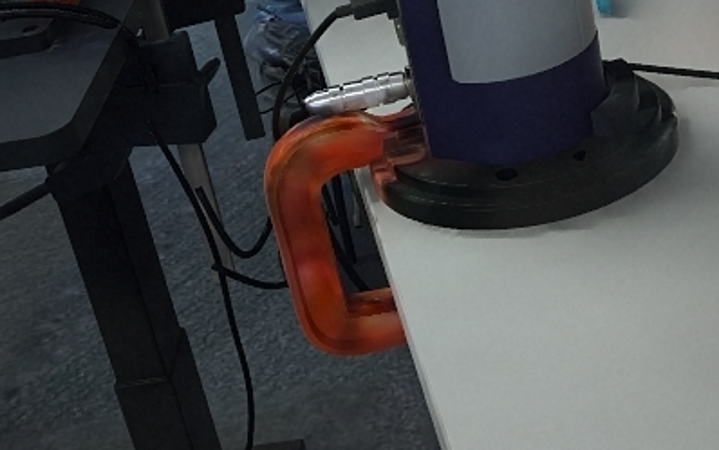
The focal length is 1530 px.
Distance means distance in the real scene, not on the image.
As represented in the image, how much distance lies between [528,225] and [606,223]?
0.037m

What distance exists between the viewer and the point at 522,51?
0.717 meters

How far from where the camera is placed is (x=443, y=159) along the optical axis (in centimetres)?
75.8

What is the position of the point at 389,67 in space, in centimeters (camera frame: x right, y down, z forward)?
(1.8, -9.5, 92.1)

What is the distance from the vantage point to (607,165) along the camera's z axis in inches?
28.61

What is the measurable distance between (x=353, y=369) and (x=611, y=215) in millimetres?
1258

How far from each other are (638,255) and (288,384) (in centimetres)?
130.6

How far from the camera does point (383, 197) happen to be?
30.25 inches

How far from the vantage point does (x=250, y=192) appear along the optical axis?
2442mm

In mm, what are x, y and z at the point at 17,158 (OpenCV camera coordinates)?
(-197, -39, 891)

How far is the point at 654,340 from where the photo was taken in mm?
628

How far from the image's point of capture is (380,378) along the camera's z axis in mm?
1929

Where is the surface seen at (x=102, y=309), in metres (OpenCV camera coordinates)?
(-0.208, 0.069, 1.247)

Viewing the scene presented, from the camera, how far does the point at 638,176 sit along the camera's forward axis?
2.392 ft

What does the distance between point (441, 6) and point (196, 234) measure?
1672 mm

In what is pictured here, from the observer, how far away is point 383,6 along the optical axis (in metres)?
0.730
